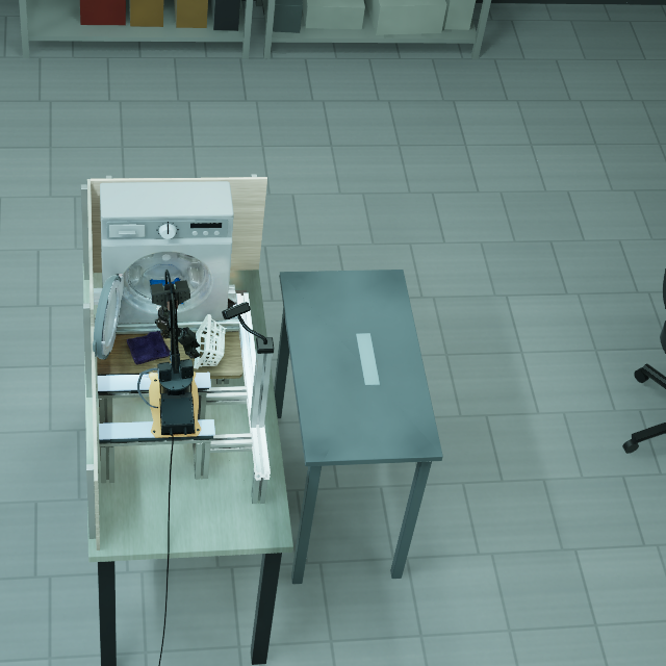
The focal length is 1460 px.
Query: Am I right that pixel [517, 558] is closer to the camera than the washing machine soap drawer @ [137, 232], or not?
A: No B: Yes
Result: A
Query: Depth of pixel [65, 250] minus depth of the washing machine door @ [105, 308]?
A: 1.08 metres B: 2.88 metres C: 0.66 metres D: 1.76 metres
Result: D
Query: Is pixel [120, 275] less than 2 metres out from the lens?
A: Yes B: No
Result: B
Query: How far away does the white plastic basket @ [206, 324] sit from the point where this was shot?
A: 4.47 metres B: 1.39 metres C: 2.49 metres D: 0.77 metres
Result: A
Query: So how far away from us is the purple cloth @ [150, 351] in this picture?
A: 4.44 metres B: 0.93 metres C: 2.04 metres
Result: A
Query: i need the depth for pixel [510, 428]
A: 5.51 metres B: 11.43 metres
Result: A
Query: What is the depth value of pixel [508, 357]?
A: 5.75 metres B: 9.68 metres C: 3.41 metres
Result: A
